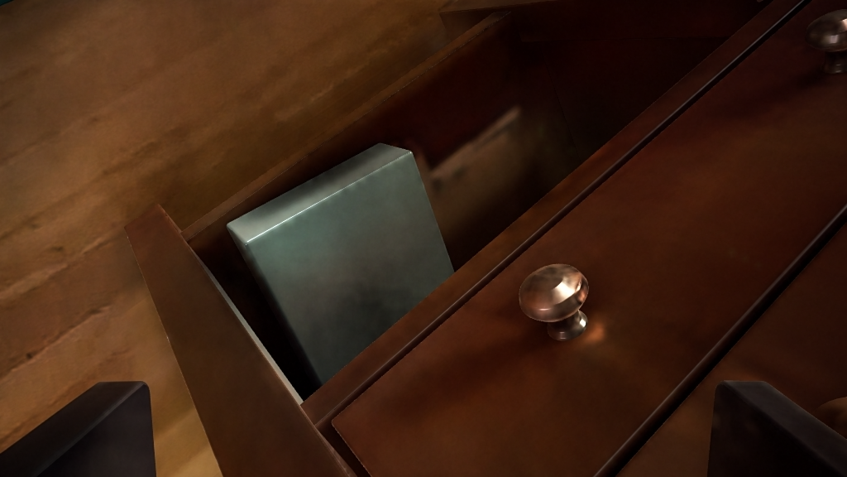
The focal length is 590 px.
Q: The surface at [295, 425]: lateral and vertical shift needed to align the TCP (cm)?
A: 5.3 to the left, 6.8 down
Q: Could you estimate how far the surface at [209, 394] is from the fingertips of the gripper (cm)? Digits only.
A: 21.1
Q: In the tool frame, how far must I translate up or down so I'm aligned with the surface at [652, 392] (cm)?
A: 3.2 down
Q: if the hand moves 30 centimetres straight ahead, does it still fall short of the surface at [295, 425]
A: no
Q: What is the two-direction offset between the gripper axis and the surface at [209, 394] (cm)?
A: 10.3 to the left, 7.4 down
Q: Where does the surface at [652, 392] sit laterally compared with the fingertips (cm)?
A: 7.1 to the right
